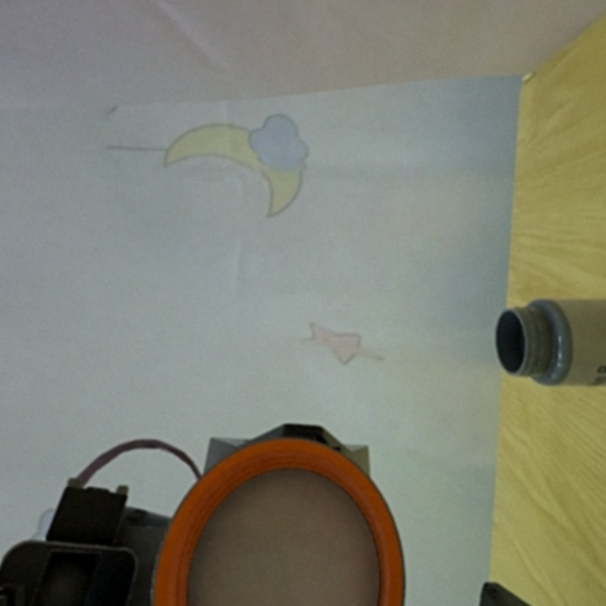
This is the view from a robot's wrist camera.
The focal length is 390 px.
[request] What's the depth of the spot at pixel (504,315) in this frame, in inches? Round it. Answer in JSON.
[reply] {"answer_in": 9}
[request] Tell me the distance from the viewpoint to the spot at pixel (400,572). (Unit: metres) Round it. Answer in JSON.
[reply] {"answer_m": 0.08}
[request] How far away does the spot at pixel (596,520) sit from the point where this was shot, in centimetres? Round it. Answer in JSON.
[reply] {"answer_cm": 29}
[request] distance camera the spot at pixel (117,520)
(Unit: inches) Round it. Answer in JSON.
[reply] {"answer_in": 6}
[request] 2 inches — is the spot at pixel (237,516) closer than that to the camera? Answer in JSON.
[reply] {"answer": false}
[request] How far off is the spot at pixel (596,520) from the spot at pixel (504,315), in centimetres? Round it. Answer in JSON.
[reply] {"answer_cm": 19}
